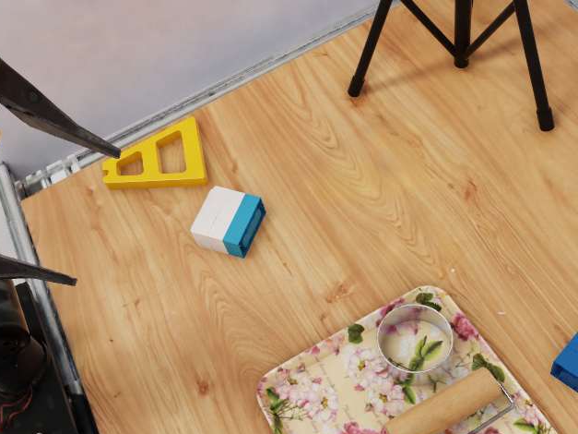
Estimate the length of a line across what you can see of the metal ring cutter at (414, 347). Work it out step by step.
Actual size ≈ 7.7 cm
Edges: (414, 304), (414, 385)
Apparent size = 385 - 304 = 81 px
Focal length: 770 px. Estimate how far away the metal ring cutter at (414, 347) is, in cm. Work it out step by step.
Depth = focal length × actual size / apparent size = 770 × 7.7 / 81 = 73.2 cm
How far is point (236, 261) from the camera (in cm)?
85.6
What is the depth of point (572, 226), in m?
0.780
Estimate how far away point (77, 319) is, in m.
0.867
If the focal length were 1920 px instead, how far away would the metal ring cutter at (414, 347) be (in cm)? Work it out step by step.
Depth = focal length × actual size / apparent size = 1920 × 7.7 / 81 = 182.5 cm
